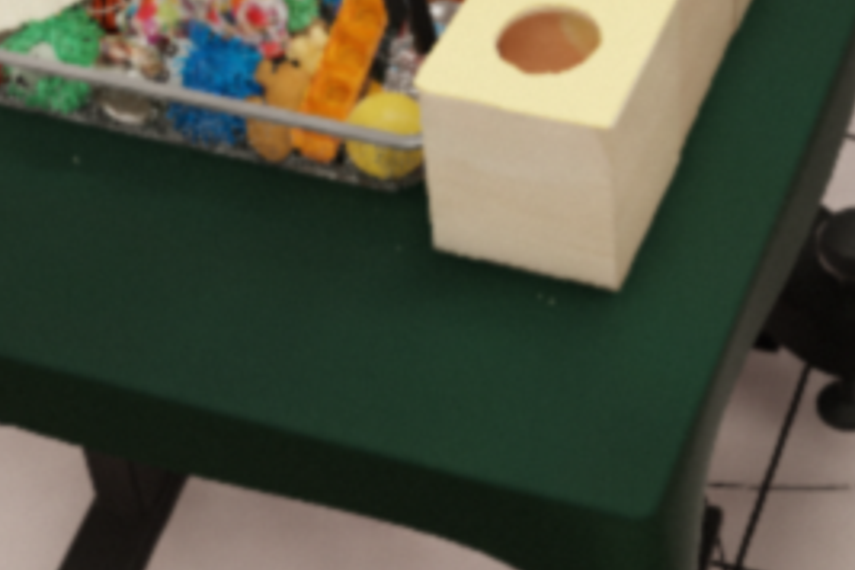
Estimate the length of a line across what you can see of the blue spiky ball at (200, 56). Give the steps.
Actual size ≈ 6.6 cm
Edges: (166, 49), (255, 69)
Apparent size = sqrt((255 - 166)^2 + (69 - 49)^2) = 91 px
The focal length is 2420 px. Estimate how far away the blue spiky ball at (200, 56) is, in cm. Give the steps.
Depth = focal length * actual size / apparent size = 2420 * 6.6 / 91 = 175.5 cm
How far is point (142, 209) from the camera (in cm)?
170.2
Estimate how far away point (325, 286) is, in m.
1.622
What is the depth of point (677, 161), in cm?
163.9
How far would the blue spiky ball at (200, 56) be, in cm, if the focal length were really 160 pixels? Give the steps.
Depth = focal length * actual size / apparent size = 160 * 6.6 / 91 = 11.6 cm
